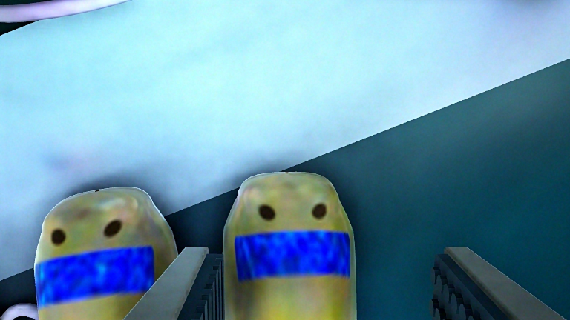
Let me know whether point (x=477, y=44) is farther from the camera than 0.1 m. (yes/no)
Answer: Yes.
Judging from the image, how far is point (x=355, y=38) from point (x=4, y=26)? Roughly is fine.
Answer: The direct distance between point (x=355, y=38) and point (x=4, y=26) works out to 0.08 m.
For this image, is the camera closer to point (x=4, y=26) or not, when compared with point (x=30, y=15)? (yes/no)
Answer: No.
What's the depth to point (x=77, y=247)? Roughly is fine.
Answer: The camera depth at point (x=77, y=247) is 0.10 m.
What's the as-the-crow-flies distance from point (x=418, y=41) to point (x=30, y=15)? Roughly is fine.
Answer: Taking depth into account, point (x=418, y=41) and point (x=30, y=15) are 0.08 m apart.
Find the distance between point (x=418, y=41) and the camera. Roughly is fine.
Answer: The camera sees point (x=418, y=41) at a depth of 0.12 m.
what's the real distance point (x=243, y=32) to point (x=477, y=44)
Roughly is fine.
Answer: Going straight from point (x=243, y=32) to point (x=477, y=44) covers 0.05 m.
